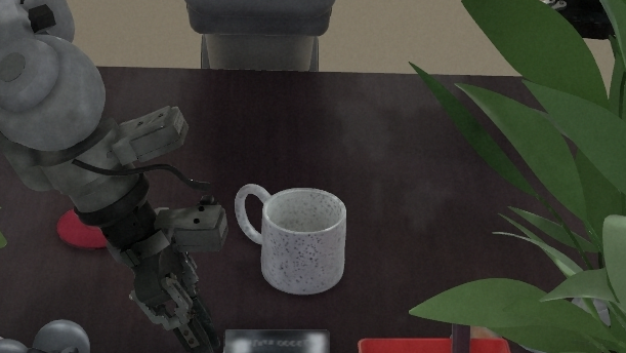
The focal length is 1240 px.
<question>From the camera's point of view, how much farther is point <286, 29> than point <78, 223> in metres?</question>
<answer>0.29</answer>
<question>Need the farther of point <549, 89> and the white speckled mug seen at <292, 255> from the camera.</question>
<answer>white speckled mug seen at <292, 255></answer>
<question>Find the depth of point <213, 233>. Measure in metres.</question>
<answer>1.09</answer>
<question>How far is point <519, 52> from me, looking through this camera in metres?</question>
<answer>1.00</answer>
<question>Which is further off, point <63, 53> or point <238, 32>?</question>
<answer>point <238, 32></answer>
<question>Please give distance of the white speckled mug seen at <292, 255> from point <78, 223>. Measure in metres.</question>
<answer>0.28</answer>
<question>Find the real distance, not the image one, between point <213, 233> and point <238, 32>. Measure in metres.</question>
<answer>0.69</answer>
